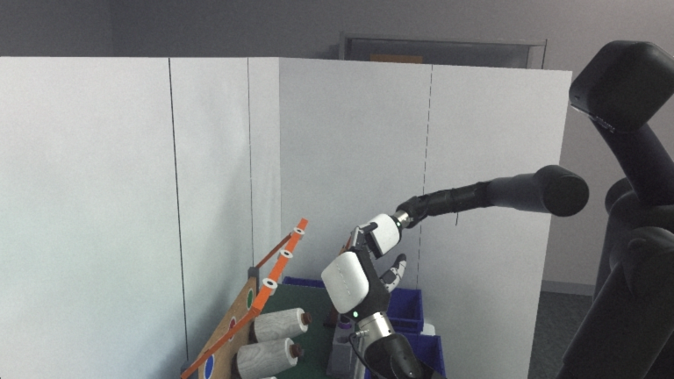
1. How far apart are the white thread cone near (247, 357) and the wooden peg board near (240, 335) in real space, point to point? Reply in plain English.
Somewhere around 3.3 inches.
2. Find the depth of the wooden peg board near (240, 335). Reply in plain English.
The wooden peg board near (240, 335) sits about 40.9 inches away.
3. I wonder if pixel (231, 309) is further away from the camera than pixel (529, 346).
No.
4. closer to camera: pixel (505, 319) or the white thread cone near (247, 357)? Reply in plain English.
Going with the white thread cone near (247, 357).
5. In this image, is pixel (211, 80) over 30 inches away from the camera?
Yes.
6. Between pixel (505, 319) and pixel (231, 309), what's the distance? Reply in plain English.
It's about 41.5 inches.
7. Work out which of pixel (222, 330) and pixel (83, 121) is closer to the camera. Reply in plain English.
The nearer one is pixel (83, 121).
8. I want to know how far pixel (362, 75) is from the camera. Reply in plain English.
Looks like 61.6 inches.
